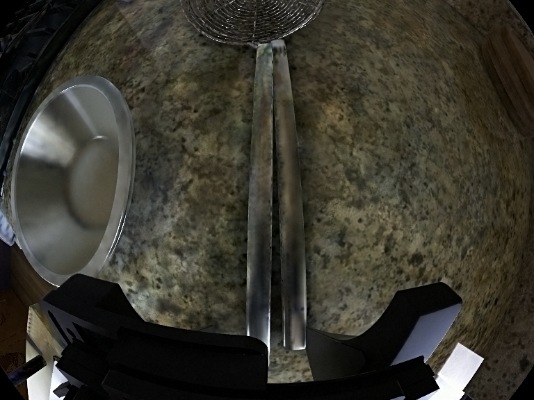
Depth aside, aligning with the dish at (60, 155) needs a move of 17.0 cm to the left and 13.2 cm up.
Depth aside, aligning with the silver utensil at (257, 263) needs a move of 0.0 cm to the left and 5.8 cm up.
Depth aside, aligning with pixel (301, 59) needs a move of 3.4 cm to the right and 19.9 cm up.
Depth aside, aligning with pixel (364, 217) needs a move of 7.6 cm to the right and 7.8 cm up.
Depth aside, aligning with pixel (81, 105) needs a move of 13.0 cm to the left and 16.6 cm up.
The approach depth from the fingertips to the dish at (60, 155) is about 2.2 cm.
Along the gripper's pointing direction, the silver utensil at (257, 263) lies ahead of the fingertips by 0.6 cm.
